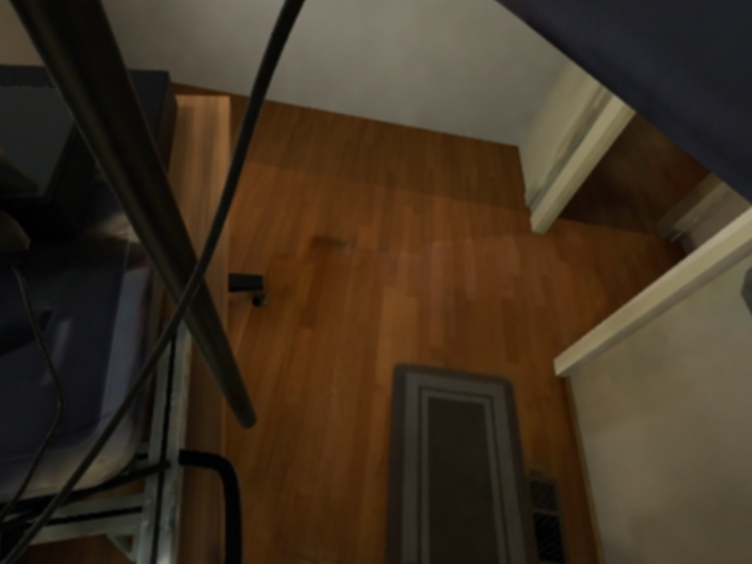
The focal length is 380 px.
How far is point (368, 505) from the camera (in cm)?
131.7
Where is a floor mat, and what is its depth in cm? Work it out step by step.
Location: (468, 457)
Endpoints: (387, 494), (528, 494)
Size in pixels = 528 - 387 = 141 px
True size: about 51.6 cm
Depth = focal length * true size / size in pixels = 380 * 51.6 / 141 = 139.1 cm
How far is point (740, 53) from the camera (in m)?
0.039
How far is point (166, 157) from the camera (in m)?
0.845
